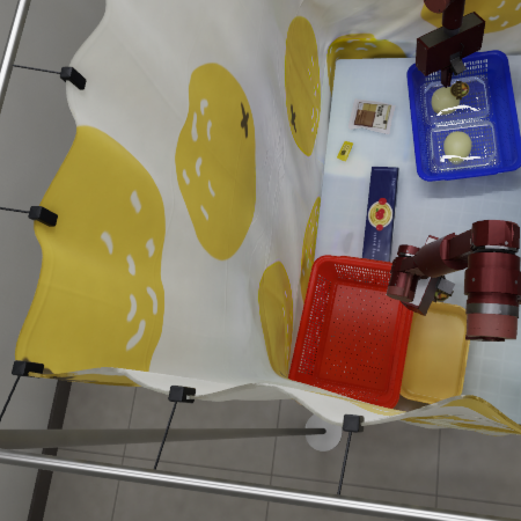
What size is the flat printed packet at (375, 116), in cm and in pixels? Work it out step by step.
Actual size ≈ 12.0 cm
Opposite edges: (350, 113), (392, 119)
Size in the image = sqrt((392 - 350)^2 + (119 - 113)^2) = 42 px
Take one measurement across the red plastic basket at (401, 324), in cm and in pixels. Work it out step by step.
Actual size ≈ 27.1 cm
Opposite edges: (301, 316), (408, 339)
Size in the image = sqrt((408 - 301)^2 + (339 - 316)^2) = 109 px
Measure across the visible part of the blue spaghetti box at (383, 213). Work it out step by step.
Actual size ≈ 7.7 cm
Opposite edges: (367, 212), (395, 214)
Size in the image = sqrt((395 - 367)^2 + (214 - 212)^2) = 28 px
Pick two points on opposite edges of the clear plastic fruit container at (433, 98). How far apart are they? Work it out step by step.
Actual size ≈ 18.6 cm
Opposite edges: (421, 106), (490, 96)
Size in the image = sqrt((490 - 421)^2 + (106 - 96)^2) = 70 px
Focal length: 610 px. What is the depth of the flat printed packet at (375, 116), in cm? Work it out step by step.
Distance = focal length * actual size / size in the image = 610 * 12.0 / 42 = 174.3 cm
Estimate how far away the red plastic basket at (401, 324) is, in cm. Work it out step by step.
Distance = focal length * actual size / size in the image = 610 * 27.1 / 109 = 151.7 cm
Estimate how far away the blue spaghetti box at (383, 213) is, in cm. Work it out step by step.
Distance = focal length * actual size / size in the image = 610 * 7.7 / 28 = 167.8 cm
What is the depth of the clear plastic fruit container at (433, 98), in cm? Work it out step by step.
Distance = focal length * actual size / size in the image = 610 * 18.6 / 70 = 162.1 cm
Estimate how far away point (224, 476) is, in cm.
228.0
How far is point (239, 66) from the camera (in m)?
1.102
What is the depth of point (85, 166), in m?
0.663
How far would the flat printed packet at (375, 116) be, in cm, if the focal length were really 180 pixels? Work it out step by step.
Distance = focal length * actual size / size in the image = 180 * 12.0 / 42 = 51.4 cm
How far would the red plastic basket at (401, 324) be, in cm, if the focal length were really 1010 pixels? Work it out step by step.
Distance = focal length * actual size / size in the image = 1010 * 27.1 / 109 = 251.1 cm
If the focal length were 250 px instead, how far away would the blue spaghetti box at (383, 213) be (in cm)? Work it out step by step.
Distance = focal length * actual size / size in the image = 250 * 7.7 / 28 = 68.8 cm
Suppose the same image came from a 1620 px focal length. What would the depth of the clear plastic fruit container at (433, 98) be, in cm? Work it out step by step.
Distance = focal length * actual size / size in the image = 1620 * 18.6 / 70 = 430.5 cm
